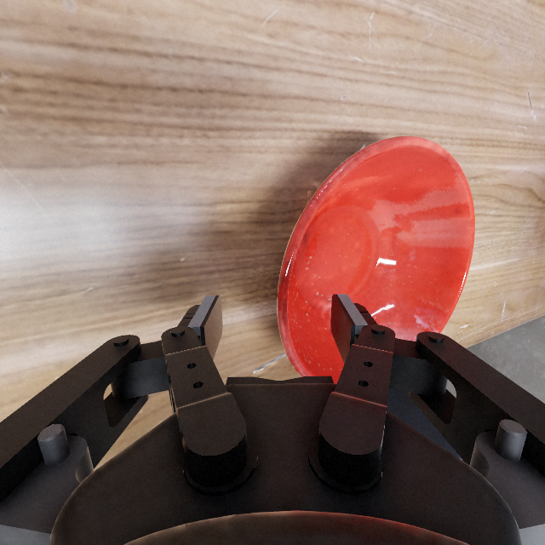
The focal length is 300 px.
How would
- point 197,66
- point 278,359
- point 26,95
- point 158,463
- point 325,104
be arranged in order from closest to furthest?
1. point 158,463
2. point 26,95
3. point 197,66
4. point 325,104
5. point 278,359

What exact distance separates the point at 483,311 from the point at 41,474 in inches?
17.28

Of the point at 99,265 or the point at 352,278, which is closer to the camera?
the point at 99,265

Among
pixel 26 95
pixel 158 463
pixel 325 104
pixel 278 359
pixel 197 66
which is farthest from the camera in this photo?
pixel 278 359

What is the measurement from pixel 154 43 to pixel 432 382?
0.186 meters

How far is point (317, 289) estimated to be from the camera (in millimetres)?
227

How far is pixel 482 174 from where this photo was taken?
292mm

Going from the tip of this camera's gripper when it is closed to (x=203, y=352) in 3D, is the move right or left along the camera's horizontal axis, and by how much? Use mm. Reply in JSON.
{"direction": "left", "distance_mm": 23}

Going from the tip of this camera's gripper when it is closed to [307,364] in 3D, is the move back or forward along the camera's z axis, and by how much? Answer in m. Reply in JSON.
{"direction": "forward", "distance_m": 0.028}

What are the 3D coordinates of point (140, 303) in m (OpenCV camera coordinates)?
(-0.075, 0.018, 0.171)

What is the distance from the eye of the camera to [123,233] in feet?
0.514

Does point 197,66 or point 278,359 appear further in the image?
point 278,359

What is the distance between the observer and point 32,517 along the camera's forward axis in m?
0.058

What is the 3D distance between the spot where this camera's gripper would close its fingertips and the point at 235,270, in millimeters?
52

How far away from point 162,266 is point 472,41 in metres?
0.290

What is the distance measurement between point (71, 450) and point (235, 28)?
19.0 cm

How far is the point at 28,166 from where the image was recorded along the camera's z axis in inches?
5.17

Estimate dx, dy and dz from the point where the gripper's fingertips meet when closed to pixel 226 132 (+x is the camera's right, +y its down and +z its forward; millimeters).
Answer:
(-27, -99, 13)

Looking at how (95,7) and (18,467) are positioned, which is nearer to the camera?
(18,467)

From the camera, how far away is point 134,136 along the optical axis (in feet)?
0.482

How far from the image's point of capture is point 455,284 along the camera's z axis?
9.01 inches

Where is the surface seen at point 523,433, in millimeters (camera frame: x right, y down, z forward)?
(55, 35, 66)

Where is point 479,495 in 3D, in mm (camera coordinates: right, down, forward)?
(38, 40, 54)

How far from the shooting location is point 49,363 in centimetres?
15.7

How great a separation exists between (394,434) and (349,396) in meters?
0.012

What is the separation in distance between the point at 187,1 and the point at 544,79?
13.84 inches

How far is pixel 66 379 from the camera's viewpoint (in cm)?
8.6
